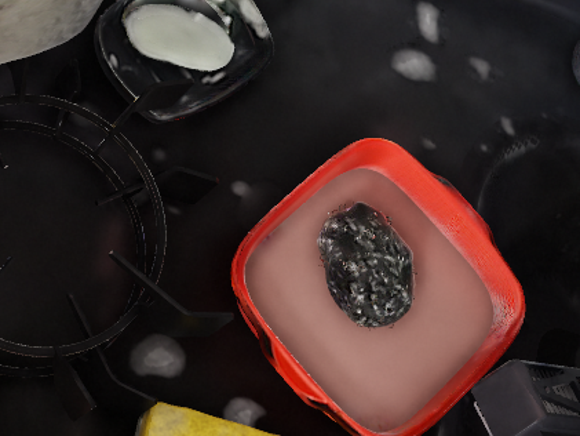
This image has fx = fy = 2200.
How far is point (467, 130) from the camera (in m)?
1.266
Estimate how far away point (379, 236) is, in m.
1.168
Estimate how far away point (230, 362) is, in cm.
116.4
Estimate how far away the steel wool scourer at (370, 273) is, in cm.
116.2
